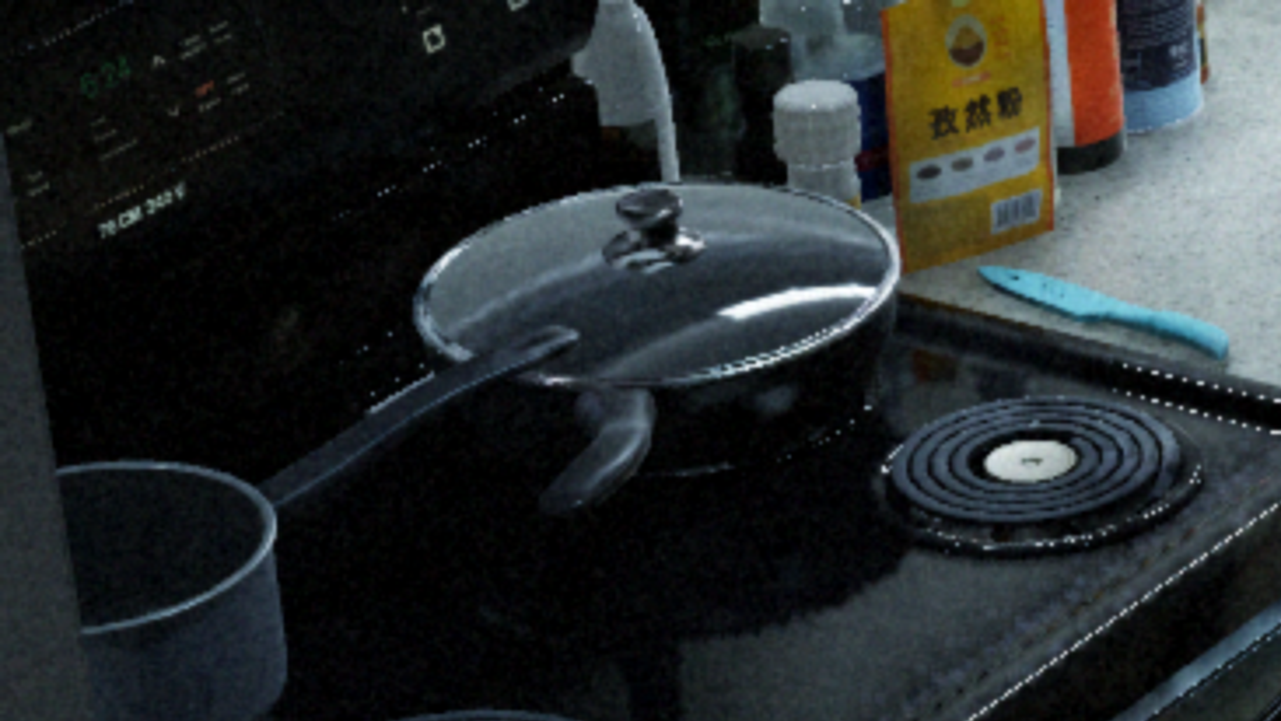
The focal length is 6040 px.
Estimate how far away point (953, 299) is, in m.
3.571
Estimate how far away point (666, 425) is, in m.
3.208
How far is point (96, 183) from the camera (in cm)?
319.5
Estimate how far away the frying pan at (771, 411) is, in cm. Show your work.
Real size: about 19.6 cm
Opposite edges: (521, 455), (874, 373)
Apparent size = sqrt((874 - 521)^2 + (455 - 373)^2) = 362 px
Depth = focal length * real size / apparent size = 6040 * 19.6 / 362 = 327.0 cm
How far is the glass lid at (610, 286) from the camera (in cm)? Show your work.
Real size: about 26.5 cm
Opposite edges: (417, 295), (898, 274)
Apparent size = sqrt((898 - 417)^2 + (295 - 274)^2) = 481 px
Depth = focal length * real size / apparent size = 6040 * 26.5 / 481 = 332.8 cm
